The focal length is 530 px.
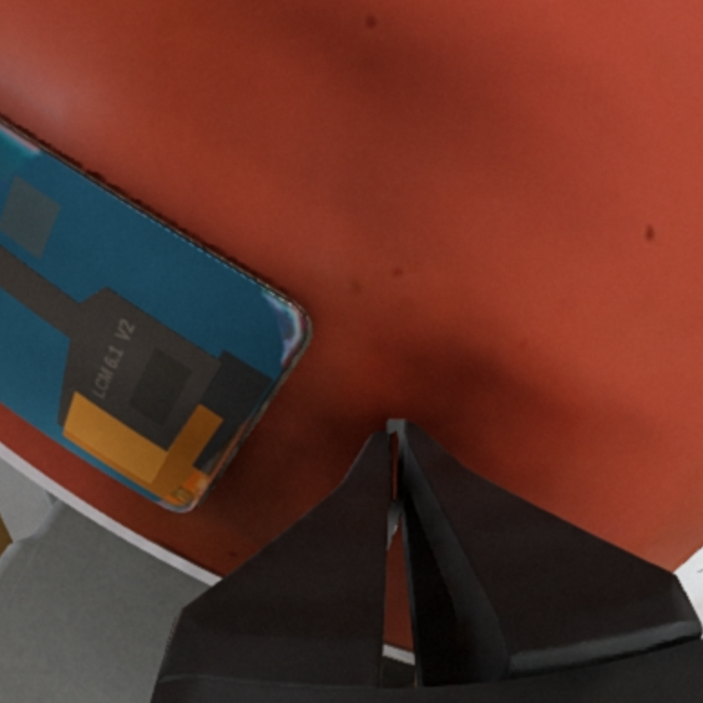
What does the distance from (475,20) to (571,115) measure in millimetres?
25

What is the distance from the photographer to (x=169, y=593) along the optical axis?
358 mm

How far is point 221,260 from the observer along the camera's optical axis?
96 millimetres

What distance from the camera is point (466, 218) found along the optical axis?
3.75 inches

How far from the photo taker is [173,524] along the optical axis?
138 millimetres

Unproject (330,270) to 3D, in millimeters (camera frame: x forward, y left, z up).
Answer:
(102, 4, 16)

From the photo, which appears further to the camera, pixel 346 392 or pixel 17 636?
pixel 17 636

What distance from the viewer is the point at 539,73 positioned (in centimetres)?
8.2

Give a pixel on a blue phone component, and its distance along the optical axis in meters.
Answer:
(138,294), 0.099 meters

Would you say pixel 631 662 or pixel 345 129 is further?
pixel 345 129

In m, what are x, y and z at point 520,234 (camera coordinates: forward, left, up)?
(0.096, -0.033, 0.022)

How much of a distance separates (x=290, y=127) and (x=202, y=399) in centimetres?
5.8

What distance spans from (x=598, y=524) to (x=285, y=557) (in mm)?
107

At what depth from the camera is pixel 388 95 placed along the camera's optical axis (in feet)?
0.282

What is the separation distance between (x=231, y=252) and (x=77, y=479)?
8.5 centimetres

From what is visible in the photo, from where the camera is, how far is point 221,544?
0.458ft

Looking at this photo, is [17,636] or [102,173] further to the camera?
[17,636]

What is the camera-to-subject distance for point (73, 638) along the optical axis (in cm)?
28.1
